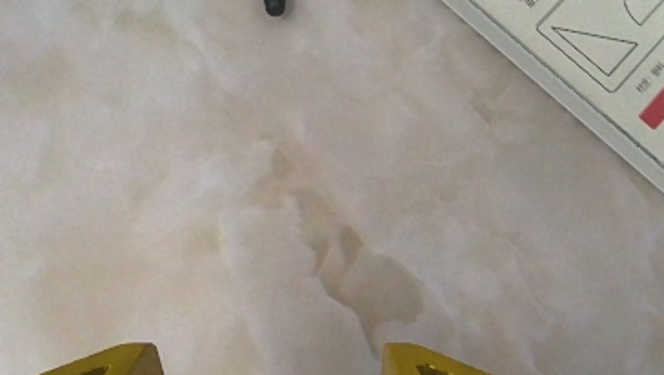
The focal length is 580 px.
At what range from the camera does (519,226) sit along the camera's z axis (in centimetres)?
20.3

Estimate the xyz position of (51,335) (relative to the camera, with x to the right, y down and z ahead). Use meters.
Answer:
(-0.091, 0.049, 0.181)

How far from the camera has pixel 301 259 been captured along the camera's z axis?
0.194 metres

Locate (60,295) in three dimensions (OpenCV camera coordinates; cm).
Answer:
(-8.9, 3.6, 18.5)

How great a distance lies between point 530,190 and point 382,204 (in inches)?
2.09

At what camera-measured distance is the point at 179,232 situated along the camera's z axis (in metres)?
0.194

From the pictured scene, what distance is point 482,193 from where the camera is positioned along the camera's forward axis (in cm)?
20.6

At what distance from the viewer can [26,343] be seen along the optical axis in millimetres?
180

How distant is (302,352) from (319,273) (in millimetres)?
27

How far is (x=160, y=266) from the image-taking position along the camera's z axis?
19.0 centimetres

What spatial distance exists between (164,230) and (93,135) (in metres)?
0.042

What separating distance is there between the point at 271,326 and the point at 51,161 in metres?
0.094

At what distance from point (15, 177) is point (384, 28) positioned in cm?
14.0

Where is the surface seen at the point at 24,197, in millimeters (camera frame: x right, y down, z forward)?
(-104, 4, 194)

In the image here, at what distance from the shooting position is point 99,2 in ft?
0.715

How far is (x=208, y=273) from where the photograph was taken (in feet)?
0.626

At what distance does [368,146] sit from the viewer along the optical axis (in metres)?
0.209
